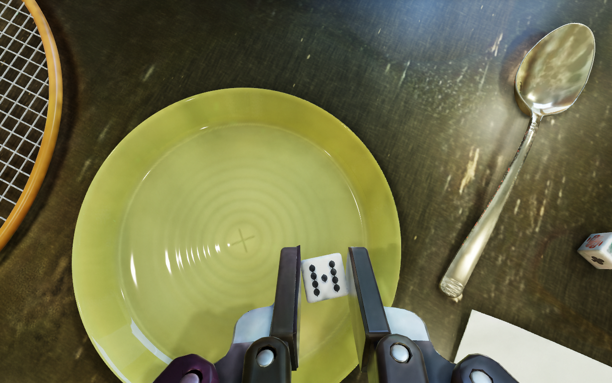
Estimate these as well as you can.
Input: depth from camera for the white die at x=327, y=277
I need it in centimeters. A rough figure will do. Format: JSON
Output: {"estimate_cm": 12}
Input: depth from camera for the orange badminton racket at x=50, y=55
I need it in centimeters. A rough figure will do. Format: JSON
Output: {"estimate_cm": 20}
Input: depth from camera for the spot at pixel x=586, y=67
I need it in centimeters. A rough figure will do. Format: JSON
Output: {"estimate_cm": 20}
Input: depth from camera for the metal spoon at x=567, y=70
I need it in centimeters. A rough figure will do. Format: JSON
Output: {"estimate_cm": 21}
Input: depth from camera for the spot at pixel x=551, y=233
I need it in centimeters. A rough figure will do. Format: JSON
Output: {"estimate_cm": 19}
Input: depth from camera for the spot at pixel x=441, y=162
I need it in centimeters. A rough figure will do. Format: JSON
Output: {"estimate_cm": 20}
